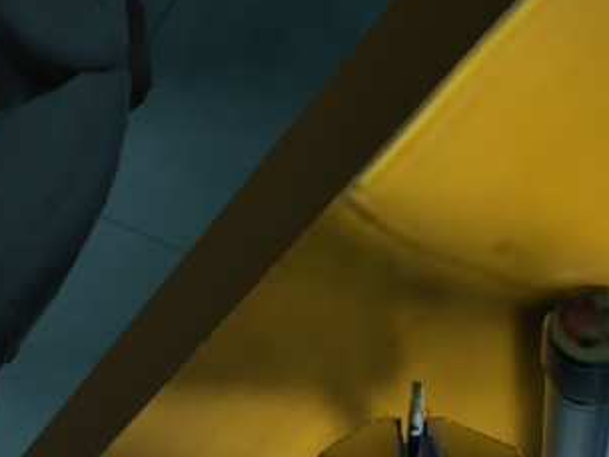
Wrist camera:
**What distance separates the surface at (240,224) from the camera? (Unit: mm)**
About 132 mm

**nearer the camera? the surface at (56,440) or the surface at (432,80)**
The surface at (432,80)

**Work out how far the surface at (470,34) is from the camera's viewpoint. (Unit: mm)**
About 95 mm

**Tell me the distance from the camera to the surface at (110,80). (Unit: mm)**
About 557 mm

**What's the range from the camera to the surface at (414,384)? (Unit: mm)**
About 108 mm

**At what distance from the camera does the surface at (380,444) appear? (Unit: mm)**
About 104 mm

